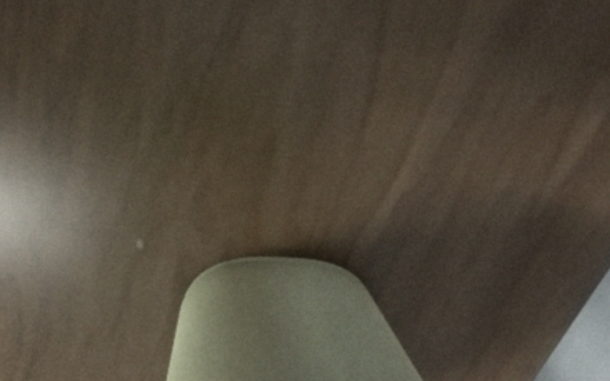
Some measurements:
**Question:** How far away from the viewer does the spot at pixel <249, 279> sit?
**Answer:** roughly 21.5 cm

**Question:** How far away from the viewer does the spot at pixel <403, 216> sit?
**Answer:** roughly 25.0 cm

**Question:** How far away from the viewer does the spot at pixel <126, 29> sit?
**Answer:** roughly 19.2 cm

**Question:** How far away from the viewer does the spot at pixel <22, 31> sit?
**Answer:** roughly 18.3 cm

